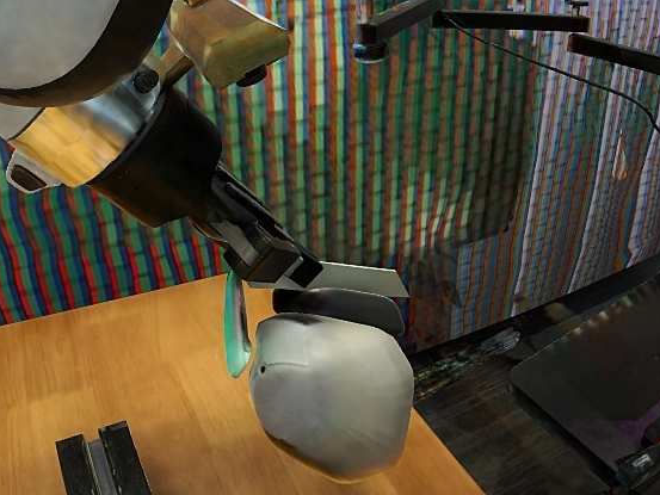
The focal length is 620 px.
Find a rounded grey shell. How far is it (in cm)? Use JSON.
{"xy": [349, 428], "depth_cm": 38.6}
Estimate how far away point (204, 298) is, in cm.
72.8
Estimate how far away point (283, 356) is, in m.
0.40
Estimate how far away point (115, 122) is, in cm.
28.1
